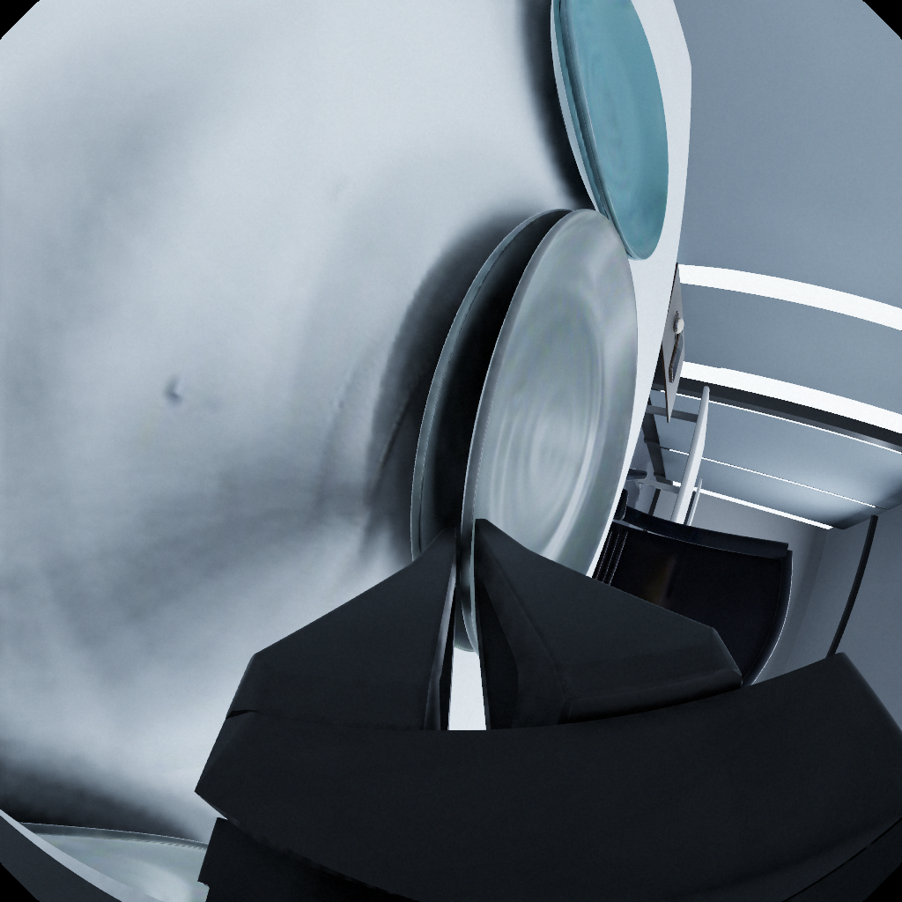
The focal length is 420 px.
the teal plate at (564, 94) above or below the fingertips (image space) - Above.
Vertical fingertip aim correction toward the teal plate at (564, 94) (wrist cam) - Up.
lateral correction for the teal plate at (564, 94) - Right 3.9cm.
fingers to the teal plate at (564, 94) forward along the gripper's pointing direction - 6.5cm.
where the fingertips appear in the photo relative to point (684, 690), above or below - Above.
